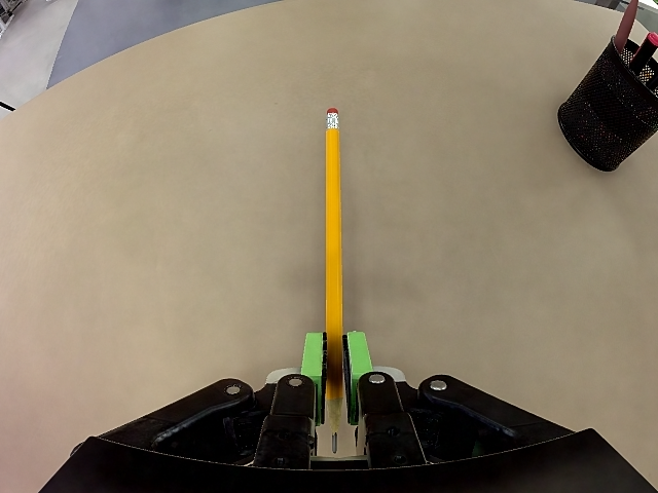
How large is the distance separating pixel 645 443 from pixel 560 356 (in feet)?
0.443

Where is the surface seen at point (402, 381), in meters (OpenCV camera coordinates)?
(0.025, 0.046, 0.106)

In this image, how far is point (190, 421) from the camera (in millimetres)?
76

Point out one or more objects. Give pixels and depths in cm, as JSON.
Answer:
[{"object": "black mesh pen holder", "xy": [607, 159], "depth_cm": 22.2}, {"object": "dusty pink pen", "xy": [629, 20], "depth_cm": 13.9}, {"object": "yellow pencil", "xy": [335, 320], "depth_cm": 14.8}]

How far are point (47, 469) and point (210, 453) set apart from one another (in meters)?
0.201

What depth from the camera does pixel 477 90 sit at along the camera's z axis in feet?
0.847

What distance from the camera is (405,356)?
0.186 metres

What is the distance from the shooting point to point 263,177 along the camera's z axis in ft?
0.733

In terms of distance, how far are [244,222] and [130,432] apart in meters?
0.159

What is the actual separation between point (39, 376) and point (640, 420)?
461mm

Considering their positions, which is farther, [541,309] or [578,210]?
[578,210]

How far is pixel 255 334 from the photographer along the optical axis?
189 millimetres

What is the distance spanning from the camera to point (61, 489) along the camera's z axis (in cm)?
1.6

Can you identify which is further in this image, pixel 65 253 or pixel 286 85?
pixel 286 85

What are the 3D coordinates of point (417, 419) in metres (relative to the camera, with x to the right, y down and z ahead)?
(0.027, 0.052, 0.091)

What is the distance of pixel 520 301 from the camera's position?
0.197m

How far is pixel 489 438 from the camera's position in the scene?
7.3 centimetres
